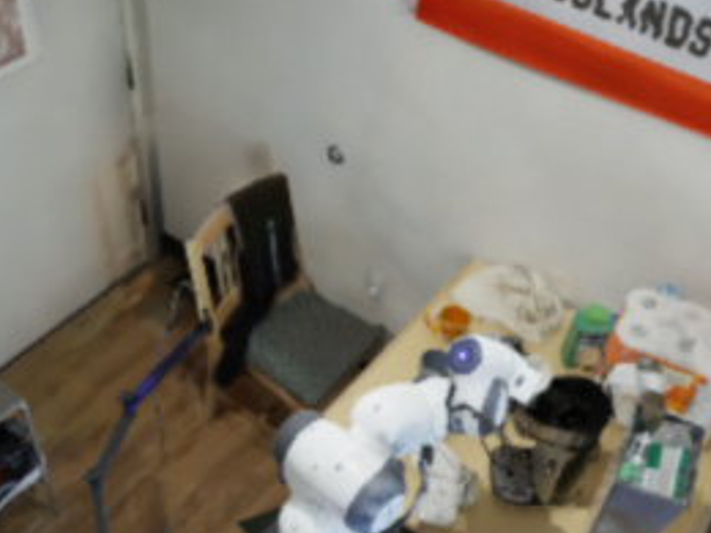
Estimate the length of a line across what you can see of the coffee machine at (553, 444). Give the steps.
Real span ≈ 18.3 cm
Edge pixels: (519, 428), (590, 462)
Apparent span = √((590 - 519)² + (462 - 428)²) = 79 px
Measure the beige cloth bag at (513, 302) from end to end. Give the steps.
Real span ≈ 26.2 cm
Edge pixels: (481, 270), (546, 336)
Apparent span = √((546 - 481)² + (336 - 270)²) = 93 px
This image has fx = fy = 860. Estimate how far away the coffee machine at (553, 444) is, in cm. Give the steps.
Distance = focal length · real span / apparent span = 860 · 18.3 / 79 = 199.2 cm
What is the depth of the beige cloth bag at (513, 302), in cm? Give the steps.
Distance = focal length · real span / apparent span = 860 · 26.2 / 93 = 242.3 cm
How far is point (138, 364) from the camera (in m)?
3.313
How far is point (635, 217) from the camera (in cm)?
224.1
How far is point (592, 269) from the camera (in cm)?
242.0
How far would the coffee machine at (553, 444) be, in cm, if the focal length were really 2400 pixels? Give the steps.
Distance = focal length · real span / apparent span = 2400 · 18.3 / 79 = 555.9 cm
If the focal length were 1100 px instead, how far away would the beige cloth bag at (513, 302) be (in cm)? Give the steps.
Distance = focal length · real span / apparent span = 1100 · 26.2 / 93 = 309.9 cm
